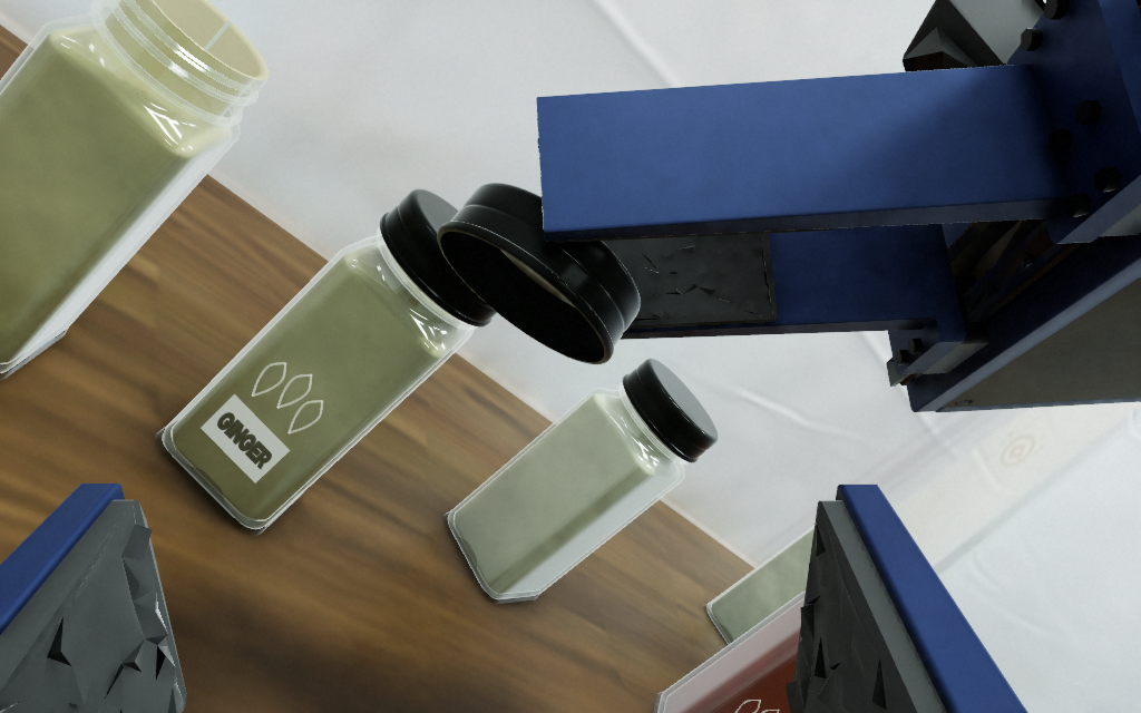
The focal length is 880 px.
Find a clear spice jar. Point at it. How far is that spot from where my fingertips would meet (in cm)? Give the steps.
Where the fingertips would meet: pixel (484, 603), depth: about 8.6 cm
Clear spice jar: pixel (357, 330), depth: about 23.1 cm
Ahead = object depth - fingertip depth = 23.1 - 8.6 = 14.5 cm
Right of the fingertips: about -4.8 cm
Down from the fingertips: about -3.1 cm
Total distance = sqrt(ahead^2 + right^2 + down^2) = sqrt(14.5^2 + (-4.8)^2 + (-3.1)^2) = 15.6 cm
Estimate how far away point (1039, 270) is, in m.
0.174
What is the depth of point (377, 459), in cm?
33.6
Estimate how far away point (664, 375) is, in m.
0.325
